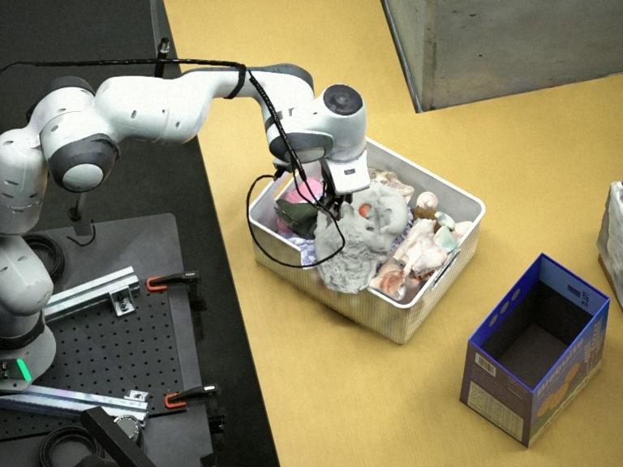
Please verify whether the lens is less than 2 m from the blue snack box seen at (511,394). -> No.
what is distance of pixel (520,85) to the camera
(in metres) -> 4.86 m.
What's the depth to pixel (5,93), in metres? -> 5.82 m.
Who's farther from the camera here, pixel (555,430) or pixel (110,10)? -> Pixel (110,10).
